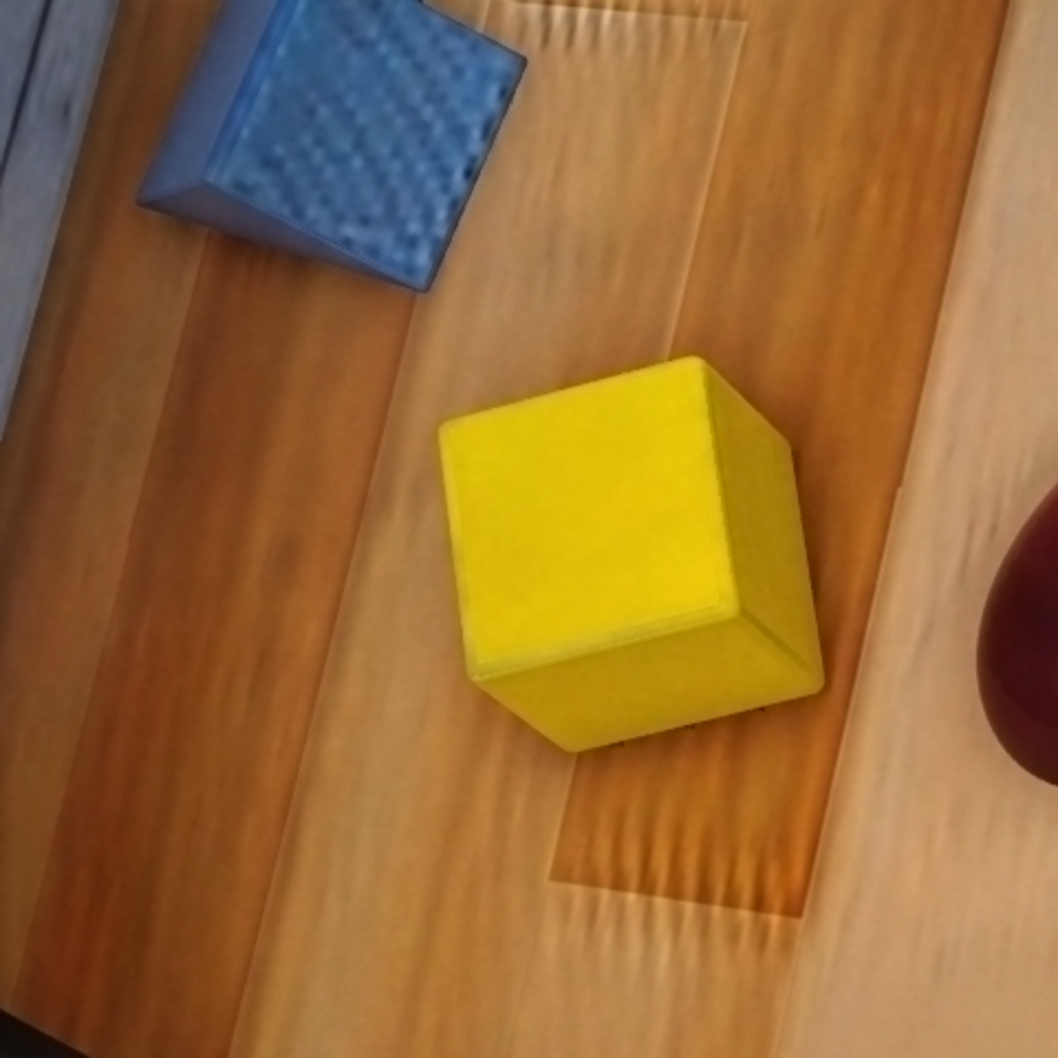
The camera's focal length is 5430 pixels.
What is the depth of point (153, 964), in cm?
58.6
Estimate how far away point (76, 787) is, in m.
0.596
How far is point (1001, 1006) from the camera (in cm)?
55.2
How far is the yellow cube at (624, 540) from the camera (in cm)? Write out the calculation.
Real span ≈ 3.9 cm
Opposite edges: (586, 383), (670, 729)
Span in pixels = √((670 − 586)² + (729 − 383)²) = 356 px
Depth = focal length × real span / span in pixels = 5430 × 3.9 / 356 = 59.5 cm
